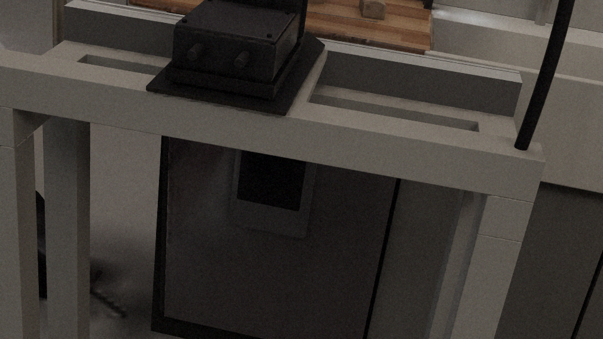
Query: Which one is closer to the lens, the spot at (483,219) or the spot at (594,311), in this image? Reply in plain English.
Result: I'd say the spot at (483,219).
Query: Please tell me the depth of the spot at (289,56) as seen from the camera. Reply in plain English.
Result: Approximately 73.4 cm.
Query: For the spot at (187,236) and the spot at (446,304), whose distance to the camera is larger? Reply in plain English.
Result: That's the spot at (187,236).
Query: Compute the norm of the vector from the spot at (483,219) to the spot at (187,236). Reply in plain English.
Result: Roughly 57.1 cm in a straight line.
